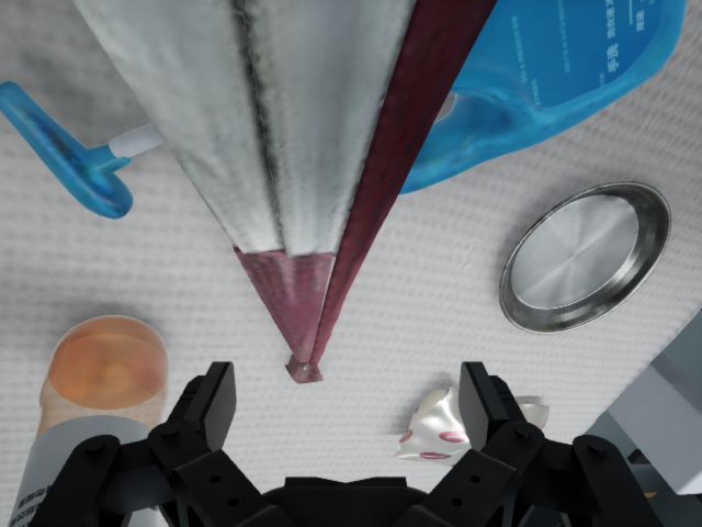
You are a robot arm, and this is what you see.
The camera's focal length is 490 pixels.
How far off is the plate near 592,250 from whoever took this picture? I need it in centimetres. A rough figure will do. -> 38cm.
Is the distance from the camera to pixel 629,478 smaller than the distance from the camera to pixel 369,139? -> Yes.
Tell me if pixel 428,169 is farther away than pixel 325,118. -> Yes.
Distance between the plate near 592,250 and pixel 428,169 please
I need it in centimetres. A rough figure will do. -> 21cm.
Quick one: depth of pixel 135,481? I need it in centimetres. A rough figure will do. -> 13cm.
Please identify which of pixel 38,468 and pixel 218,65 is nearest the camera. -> Pixel 218,65.
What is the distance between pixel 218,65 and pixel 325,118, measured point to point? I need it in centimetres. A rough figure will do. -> 5cm.
